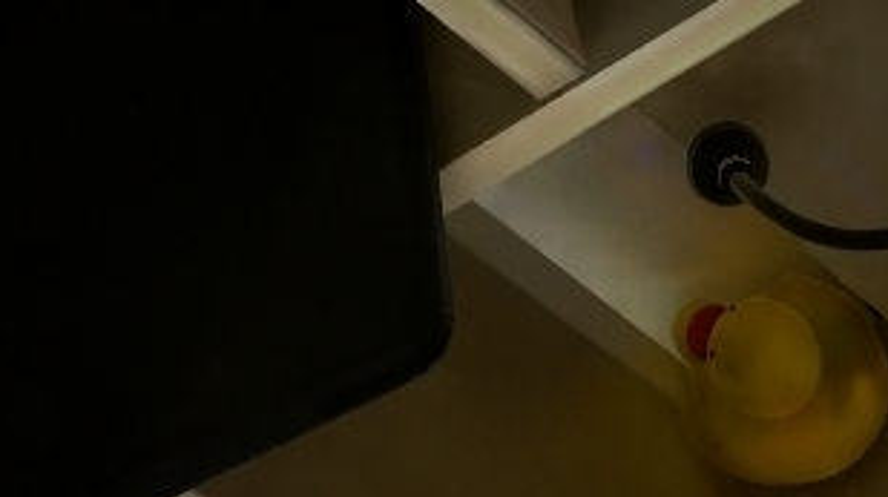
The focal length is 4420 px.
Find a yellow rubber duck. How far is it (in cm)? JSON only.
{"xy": [791, 417], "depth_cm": 172.8}
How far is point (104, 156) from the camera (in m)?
1.34
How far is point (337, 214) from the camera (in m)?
1.27
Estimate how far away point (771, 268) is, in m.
1.79
